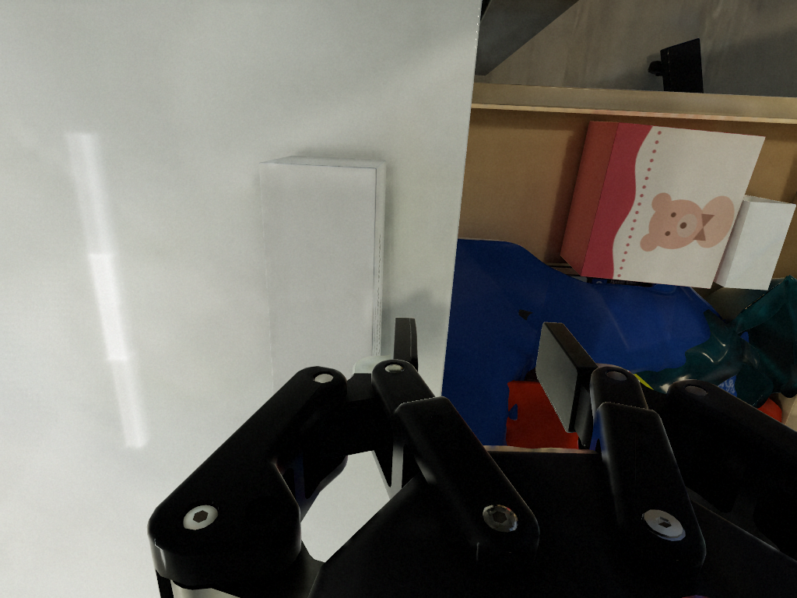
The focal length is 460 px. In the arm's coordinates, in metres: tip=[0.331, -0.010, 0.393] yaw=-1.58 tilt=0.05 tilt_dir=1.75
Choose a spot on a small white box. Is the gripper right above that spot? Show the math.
Small white box: pixel (768, 221)
Where the gripper would land: (445, 206)
Gap right in the picture: about 0.264 m
Gap up in the picture: about 0.009 m (measured parallel to the ground, though from here the point appears below the landing spot)
Picture right, in the arm's axes = (cos(yaw), sin(yaw)) = (cos(-1.58), sin(-1.58)) = (-0.009, -1.000)
Picture up, in the arm's axes = (-sin(yaw), cos(yaw)) = (1.000, -0.009)
Move = gap right * picture right + gap up * picture up = 0.264 * (-0.009, -1.000) + 0.009 * (1.000, -0.009) = (0.007, -0.264) m
Goal = tip + move = (0.331, -0.010) + (0.007, -0.264) = (0.338, -0.274) m
Length of the move = sqrt(0.007^2 + (-0.264)^2) = 0.264 m
Lined up (within 0.02 m)? 0.264 >= 0.02, so no
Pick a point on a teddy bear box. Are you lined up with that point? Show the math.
Teddy bear box: pixel (683, 191)
Where the gripper would land: (445, 206)
Gap right in the picture: about 0.194 m
Gap up in the picture: about 0.030 m
Picture right, in the arm's axes = (cos(yaw), sin(yaw)) = (cos(-1.58), sin(-1.58)) = (-0.009, -1.000)
Picture up, in the arm's axes = (-sin(yaw), cos(yaw)) = (1.000, -0.009)
Move = gap right * picture right + gap up * picture up = 0.194 * (-0.009, -1.000) + 0.030 * (1.000, -0.009) = (0.028, -0.194) m
Goal = tip + move = (0.331, -0.010) + (0.028, -0.194) = (0.359, -0.204) m
Length of the move = sqrt(0.028^2 + (-0.194)^2) = 0.196 m
Lined up (within 0.02 m)? 0.196 >= 0.02, so no
